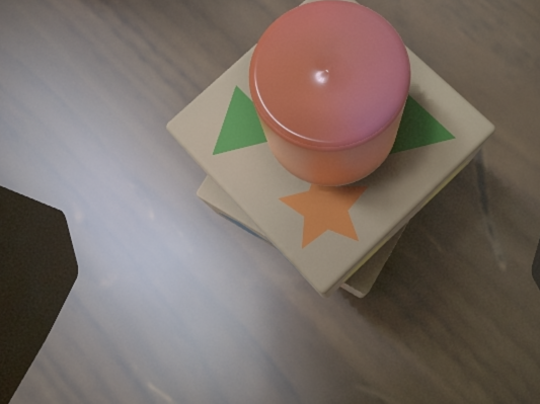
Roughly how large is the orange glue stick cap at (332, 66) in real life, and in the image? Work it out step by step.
Physical size ≈ 3.4 cm
Endpoints: (300, 179), (351, 2)
Apparent size = sqrt((351 - 300)^2 + (179 - 2)^2) = 184 px
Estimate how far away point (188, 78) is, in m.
0.176
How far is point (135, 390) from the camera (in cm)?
15.7
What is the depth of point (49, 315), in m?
0.077
